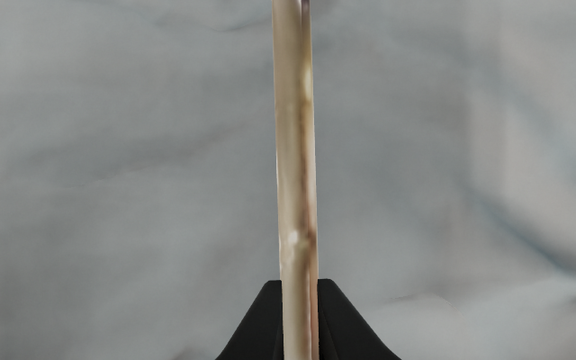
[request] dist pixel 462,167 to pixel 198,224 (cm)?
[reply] 10
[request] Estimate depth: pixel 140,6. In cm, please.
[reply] 22
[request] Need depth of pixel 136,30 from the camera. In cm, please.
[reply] 22
